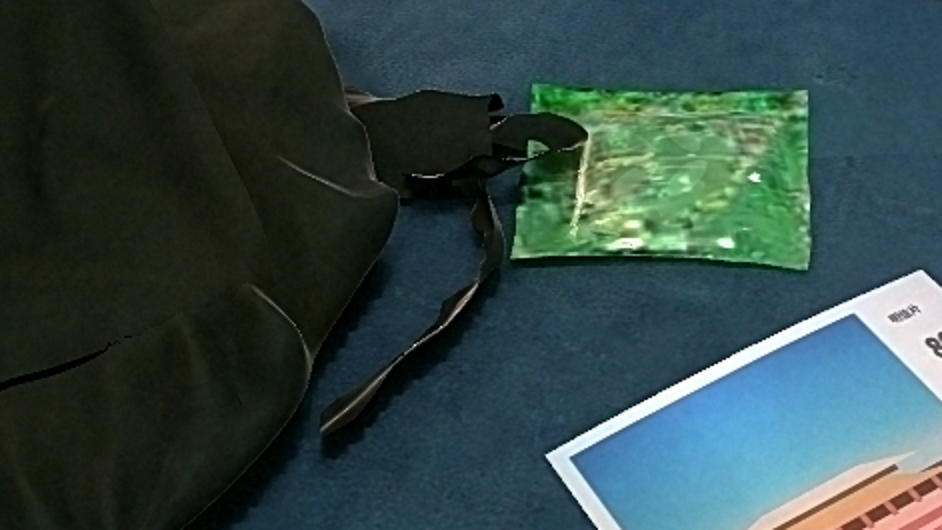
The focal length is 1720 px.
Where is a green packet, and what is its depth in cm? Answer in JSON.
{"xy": [745, 149], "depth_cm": 58.7}
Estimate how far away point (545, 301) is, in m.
0.55
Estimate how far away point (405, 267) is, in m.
0.56
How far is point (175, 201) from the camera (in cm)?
50.2
